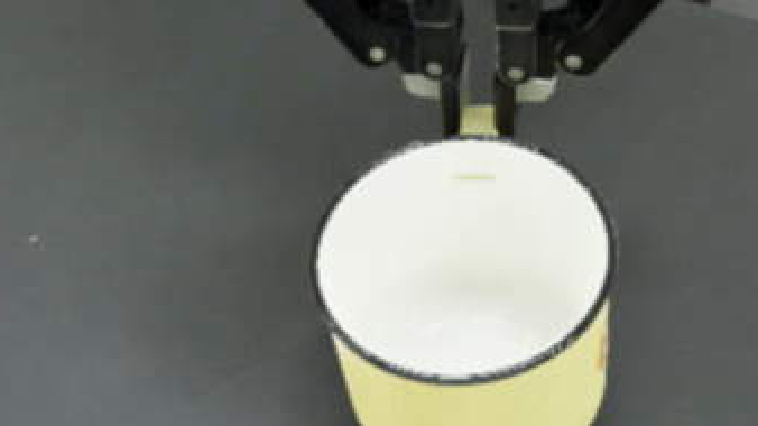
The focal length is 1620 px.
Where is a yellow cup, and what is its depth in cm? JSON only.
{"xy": [512, 353], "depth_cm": 57.6}
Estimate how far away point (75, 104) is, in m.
0.69
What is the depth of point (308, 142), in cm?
65.5
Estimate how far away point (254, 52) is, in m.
0.69
